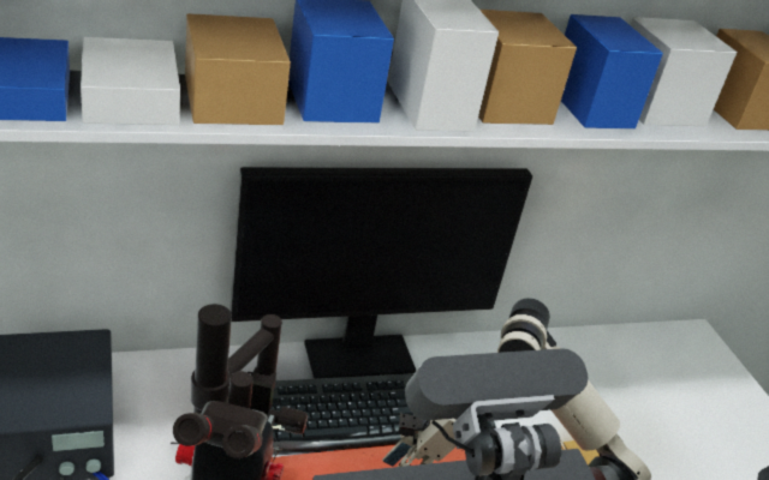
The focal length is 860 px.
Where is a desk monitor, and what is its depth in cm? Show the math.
Pixel: (433, 244)
Edges: (232, 272), (503, 274)
Span in the image = √((503 - 232)² + (274 - 272)²) = 271 px
Physical span ≈ 52.8 cm
Distance = focal length · physical span / span in the image = 860 · 52.8 / 271 = 167.6 cm
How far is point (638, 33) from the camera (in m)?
1.434
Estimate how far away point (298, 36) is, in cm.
130.4
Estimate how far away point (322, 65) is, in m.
1.239
